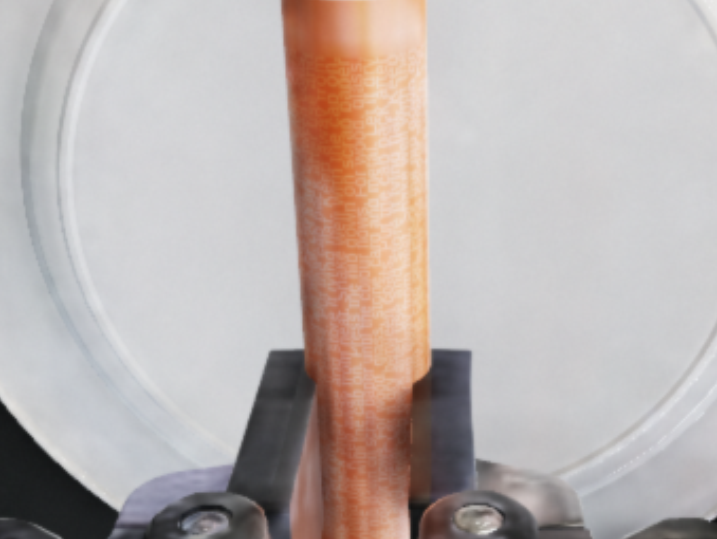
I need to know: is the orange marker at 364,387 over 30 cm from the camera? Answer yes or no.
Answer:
No
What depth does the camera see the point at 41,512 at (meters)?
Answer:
0.268 m, roughly.
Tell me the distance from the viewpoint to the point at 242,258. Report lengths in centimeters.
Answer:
The point at 242,258 sits about 22.6 cm away.
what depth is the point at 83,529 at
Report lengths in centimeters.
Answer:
About 26.9 cm.
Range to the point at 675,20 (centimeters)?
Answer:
That's 20.2 cm.
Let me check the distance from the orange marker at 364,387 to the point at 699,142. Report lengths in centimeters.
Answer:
Close to 9.3 cm.
